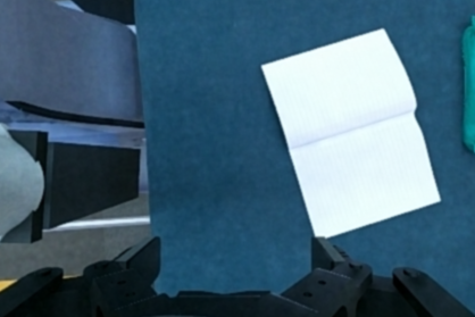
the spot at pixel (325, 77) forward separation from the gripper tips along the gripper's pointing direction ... 25.5 centimeters
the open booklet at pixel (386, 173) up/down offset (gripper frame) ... 2.6 centimeters up
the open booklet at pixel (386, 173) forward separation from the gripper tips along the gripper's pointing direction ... 26.1 centimeters
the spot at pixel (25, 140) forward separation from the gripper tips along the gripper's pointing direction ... 24.0 centimeters
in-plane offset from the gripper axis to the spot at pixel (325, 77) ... 12.5 centimeters to the right, then 17.8 centimeters up
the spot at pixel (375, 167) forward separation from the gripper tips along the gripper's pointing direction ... 26.0 centimeters
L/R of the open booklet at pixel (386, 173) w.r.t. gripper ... right
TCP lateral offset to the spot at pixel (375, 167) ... 20.6 centimeters to the right
